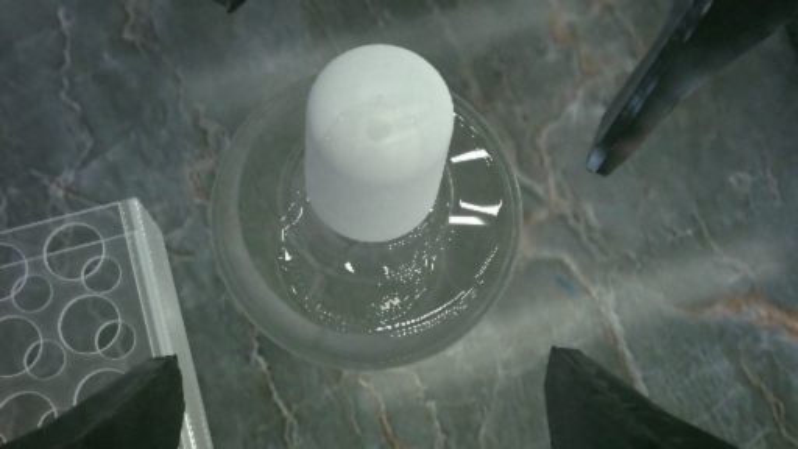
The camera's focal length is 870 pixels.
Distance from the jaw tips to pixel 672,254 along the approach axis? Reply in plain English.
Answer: 3.4 in more.
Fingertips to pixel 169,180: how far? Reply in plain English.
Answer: Roughly 5.3 in.
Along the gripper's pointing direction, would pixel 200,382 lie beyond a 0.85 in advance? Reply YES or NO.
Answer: YES
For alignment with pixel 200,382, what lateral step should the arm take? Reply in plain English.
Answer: I'd say 1.9 in to the left.
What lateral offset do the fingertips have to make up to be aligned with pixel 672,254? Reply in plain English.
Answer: About 3.6 in to the right, I think.
